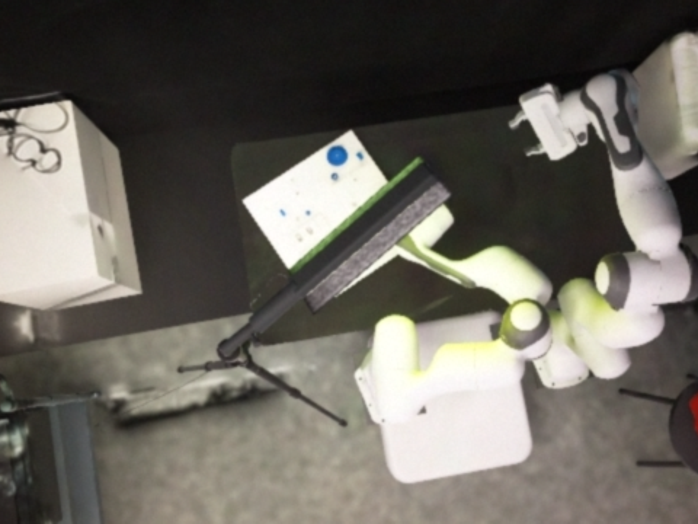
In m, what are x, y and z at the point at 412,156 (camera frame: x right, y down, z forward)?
(0.189, -0.314, 2.264)

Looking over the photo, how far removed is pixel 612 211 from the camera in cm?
225.7

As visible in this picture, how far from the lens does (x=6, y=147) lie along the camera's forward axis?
7.958ft

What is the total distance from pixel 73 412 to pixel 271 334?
0.98 m

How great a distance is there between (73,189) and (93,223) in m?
0.12

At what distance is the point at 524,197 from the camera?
2.26 meters

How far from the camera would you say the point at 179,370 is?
2851 millimetres

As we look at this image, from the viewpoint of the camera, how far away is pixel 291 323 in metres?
2.19

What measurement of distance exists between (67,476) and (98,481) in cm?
30.3

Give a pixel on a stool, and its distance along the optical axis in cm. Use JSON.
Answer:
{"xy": [678, 417], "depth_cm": 247.4}

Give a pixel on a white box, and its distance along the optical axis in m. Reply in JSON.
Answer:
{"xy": [45, 197], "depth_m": 2.407}

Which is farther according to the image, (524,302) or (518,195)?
(518,195)

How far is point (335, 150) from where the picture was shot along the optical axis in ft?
7.33

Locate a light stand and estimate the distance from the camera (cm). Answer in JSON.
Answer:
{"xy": [320, 264], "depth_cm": 159.6}

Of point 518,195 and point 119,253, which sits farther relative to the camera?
point 119,253

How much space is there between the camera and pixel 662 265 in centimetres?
151.6

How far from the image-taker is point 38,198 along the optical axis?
2.41 meters

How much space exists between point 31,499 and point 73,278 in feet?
2.13

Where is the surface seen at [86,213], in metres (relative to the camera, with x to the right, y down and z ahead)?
(-0.816, -0.152, 2.404)

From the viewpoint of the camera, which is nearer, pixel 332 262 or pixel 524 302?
pixel 332 262
